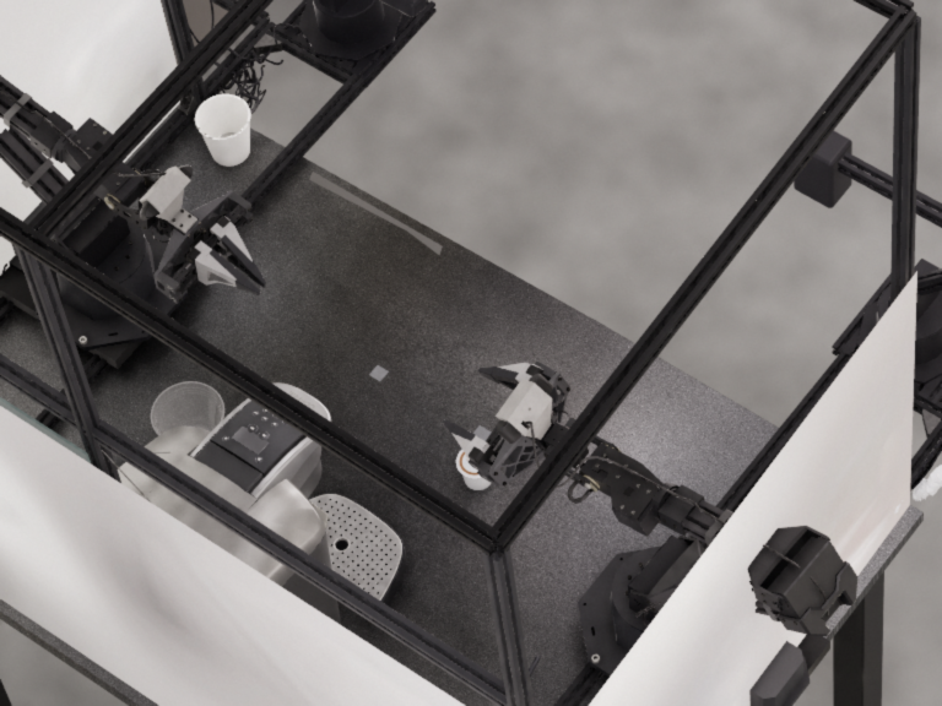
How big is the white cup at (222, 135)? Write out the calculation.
Real size ≈ 9.9 cm
Opposite edges: (222, 94), (222, 165)
Size in the image = 165 - 94 = 71 px
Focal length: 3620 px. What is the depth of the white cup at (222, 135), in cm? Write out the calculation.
Distance from the camera = focal length * real size / size in the image = 3620 * 9.9 / 71 = 504.8 cm
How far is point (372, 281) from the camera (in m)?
4.873
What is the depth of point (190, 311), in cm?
487.2
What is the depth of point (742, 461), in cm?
467.5
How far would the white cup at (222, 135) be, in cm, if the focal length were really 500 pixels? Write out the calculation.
Distance from the camera = focal length * real size / size in the image = 500 * 9.9 / 71 = 69.7 cm
